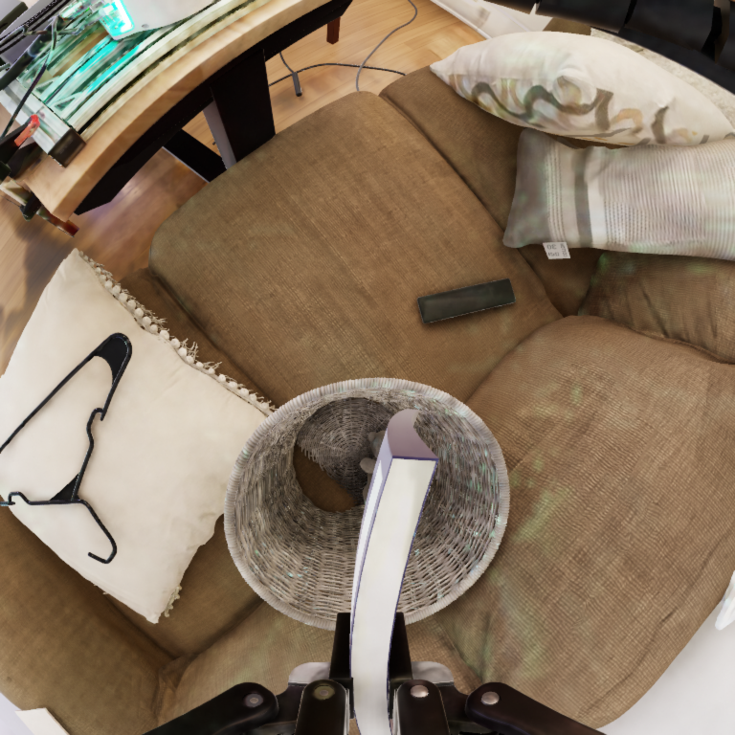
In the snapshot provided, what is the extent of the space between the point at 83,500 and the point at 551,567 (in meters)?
0.559

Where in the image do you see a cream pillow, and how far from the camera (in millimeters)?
(582,81), 309 millimeters

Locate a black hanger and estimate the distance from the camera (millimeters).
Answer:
(117,359), 392 millimeters

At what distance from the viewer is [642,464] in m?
0.304

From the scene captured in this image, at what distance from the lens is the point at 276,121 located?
1046mm

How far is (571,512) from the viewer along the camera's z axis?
1.063ft

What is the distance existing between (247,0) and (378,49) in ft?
3.678

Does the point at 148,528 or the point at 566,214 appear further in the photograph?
the point at 566,214

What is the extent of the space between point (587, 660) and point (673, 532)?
0.147 metres

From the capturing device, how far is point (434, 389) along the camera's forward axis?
338 millimetres

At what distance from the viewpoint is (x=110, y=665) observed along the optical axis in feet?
1.337

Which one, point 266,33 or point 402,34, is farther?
point 402,34

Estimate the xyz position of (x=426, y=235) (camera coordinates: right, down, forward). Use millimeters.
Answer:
(99, -221, 602)

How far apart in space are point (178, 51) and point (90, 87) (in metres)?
0.114

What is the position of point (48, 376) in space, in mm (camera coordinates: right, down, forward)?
(-439, 13, 389)

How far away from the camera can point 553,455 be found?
1.255 feet

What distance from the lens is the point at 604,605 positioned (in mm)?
254

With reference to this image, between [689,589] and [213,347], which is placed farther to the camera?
[213,347]

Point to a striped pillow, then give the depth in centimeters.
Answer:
(690,183), 37.3 centimeters

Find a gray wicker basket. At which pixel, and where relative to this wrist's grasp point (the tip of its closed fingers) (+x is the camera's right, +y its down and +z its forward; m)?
(267, 448), offset (-0.109, -0.012, 0.273)

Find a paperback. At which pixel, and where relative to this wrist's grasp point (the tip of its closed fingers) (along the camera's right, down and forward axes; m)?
(377, 596), offset (0.002, -0.041, -0.034)

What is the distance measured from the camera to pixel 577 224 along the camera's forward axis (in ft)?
1.635
